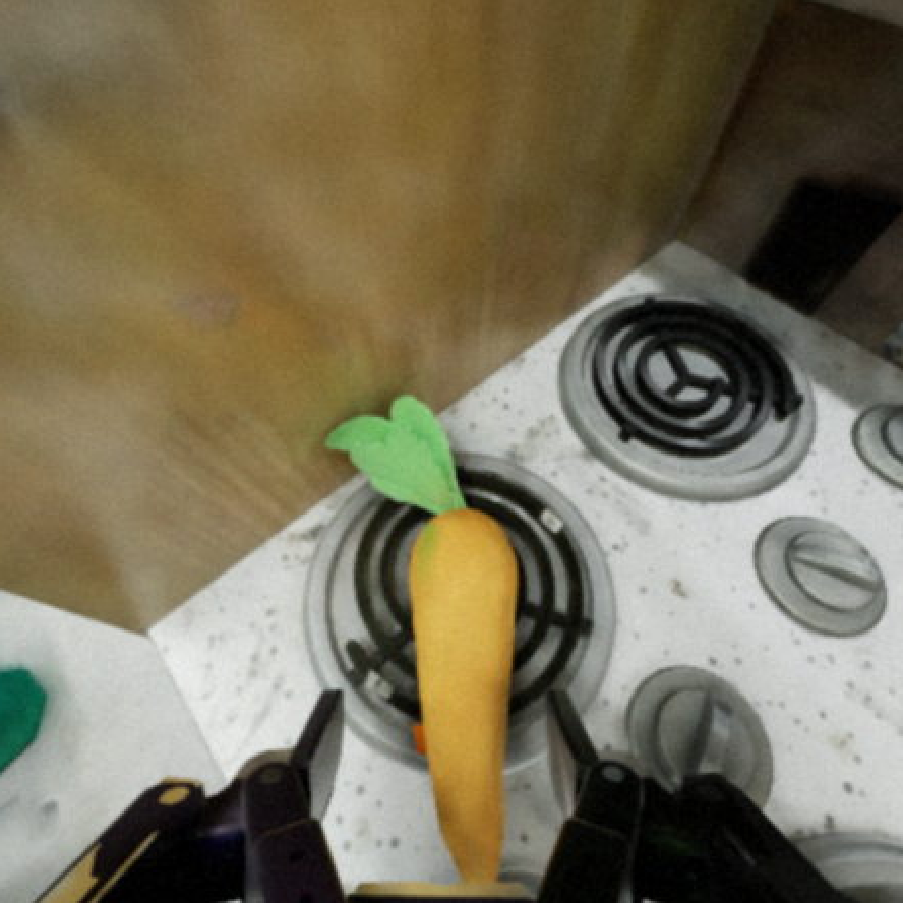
what's the side-to-side gap from the fingers to the hob knob at pixel (x=851, y=588)
right 0.171 metres
what's the side-to-side gap from the fingers to the carrot plush toy at pixel (x=458, y=560)
right 0.005 metres
what's the side-to-side gap from the fingers to the spot at pixel (x=737, y=698)
right 0.114 metres
what's the side-to-side gap from the fingers to the spot at pixel (x=407, y=704)
left 0.014 metres
